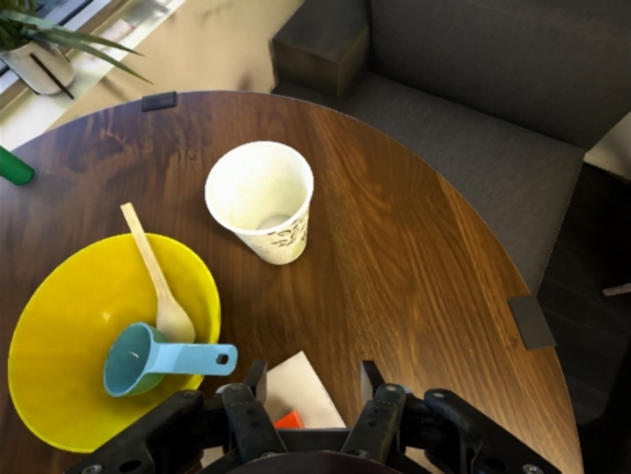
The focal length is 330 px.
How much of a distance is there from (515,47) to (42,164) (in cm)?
125.3

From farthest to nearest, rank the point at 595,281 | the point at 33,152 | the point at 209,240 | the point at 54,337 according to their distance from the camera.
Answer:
the point at 595,281 > the point at 33,152 > the point at 209,240 > the point at 54,337

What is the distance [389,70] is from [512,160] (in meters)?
0.570

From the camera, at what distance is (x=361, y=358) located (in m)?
0.319

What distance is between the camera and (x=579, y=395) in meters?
1.209

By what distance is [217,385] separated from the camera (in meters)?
0.317

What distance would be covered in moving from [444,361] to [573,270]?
4.705 ft

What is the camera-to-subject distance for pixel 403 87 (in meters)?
1.321

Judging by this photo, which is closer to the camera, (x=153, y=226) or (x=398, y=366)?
(x=398, y=366)

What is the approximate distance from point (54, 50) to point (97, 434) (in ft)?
2.603

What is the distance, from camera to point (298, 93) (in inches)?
52.58

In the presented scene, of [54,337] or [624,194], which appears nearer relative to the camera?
[54,337]

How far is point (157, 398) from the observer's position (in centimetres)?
30.6

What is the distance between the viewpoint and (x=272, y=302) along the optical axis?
1.136 feet

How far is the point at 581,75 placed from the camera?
101.2cm

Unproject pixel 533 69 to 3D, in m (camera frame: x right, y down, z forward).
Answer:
(0.695, -0.532, 1.062)

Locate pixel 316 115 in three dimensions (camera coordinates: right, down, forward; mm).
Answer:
(2, -162, 444)

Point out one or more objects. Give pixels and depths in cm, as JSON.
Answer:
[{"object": "white patterned paper cup", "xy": [236, 197], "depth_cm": 31.8}, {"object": "green potted plant", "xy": [32, 60], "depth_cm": 66.8}, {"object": "green cylinder block", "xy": [13, 173], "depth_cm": 40.7}, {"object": "cream spoon", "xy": [174, 325], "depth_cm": 31.2}, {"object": "blue utensil", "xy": [133, 373], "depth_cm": 31.4}]
